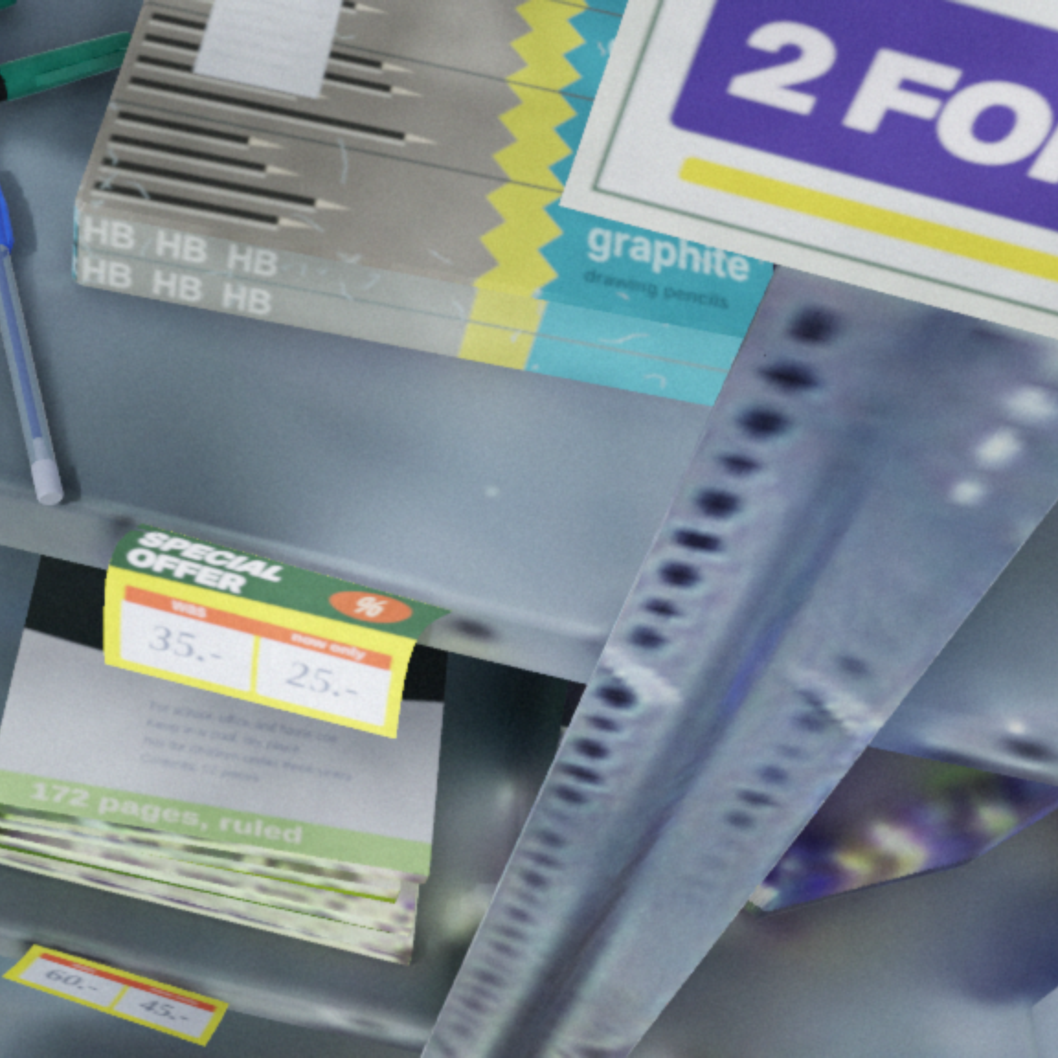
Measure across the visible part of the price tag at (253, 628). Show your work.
Real size ~ 9.8 cm
Endpoints: (104, 588), (405, 670)
Size in the image = sqrt((405 - 104)**2 + (670 - 588)**2) = 312 px
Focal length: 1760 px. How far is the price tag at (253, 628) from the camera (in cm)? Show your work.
Depth = focal length * real size / size in the image = 1760 * 9.8 / 312 = 55.3 cm
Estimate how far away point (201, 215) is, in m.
0.56
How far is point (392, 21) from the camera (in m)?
0.62
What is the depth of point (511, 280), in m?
0.57
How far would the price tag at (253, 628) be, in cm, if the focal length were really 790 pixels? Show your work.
Depth = focal length * real size / size in the image = 790 * 9.8 / 312 = 24.8 cm
